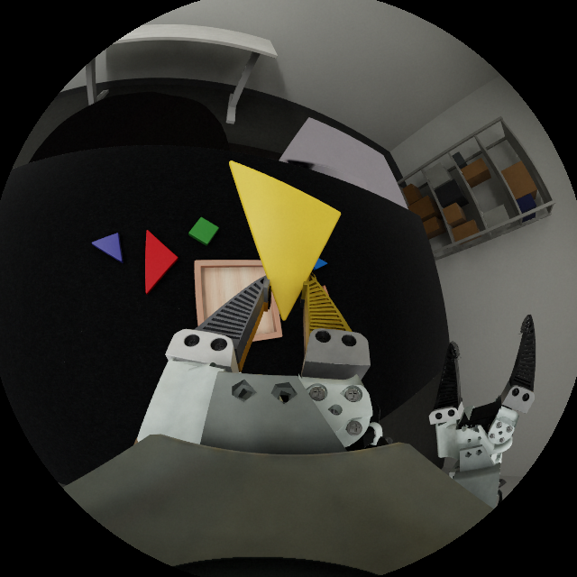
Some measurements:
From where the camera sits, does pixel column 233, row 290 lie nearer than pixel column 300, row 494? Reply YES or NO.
NO
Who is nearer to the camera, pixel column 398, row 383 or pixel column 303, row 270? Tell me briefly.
It's pixel column 303, row 270.
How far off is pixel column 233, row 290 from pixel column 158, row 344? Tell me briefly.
Roughly 0.135 m.
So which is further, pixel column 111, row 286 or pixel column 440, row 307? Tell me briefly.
Pixel column 440, row 307, it's more distant.
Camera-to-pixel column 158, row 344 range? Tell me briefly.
About 0.234 m from the camera.
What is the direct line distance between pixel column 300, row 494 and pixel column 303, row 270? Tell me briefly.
Estimated: 0.103 m.
